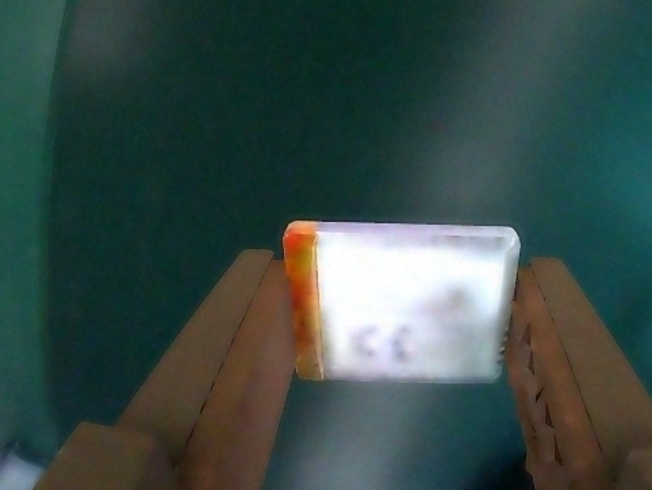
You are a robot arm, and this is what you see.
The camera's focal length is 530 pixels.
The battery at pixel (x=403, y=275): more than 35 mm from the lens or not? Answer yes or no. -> Yes
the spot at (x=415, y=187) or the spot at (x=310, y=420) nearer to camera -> The spot at (x=415, y=187)
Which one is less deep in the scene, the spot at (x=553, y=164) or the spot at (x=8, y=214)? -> The spot at (x=553, y=164)
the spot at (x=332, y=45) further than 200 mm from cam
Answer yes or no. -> No
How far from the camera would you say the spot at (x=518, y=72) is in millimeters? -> 141 mm
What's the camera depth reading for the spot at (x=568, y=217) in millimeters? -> 159 mm
